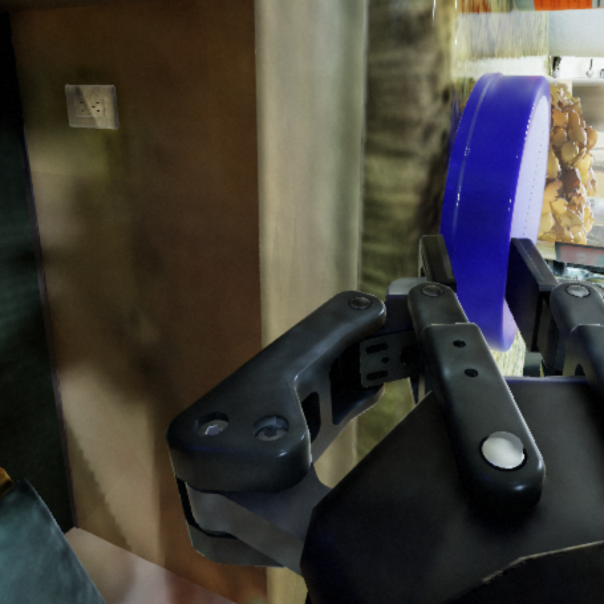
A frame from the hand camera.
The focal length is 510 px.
the spot at pixel x=510, y=494 depth from viewpoint	0.07 metres
camera proximity the spot at pixel x=446, y=539 vs the spot at pixel x=348, y=325	the spot at pixel x=446, y=539
farther from lens, the spot at pixel x=543, y=396 or the spot at pixel x=392, y=299	the spot at pixel x=392, y=299
depth of the spot at pixel x=459, y=580	0.06 metres
depth of the spot at pixel x=225, y=542	0.10 metres
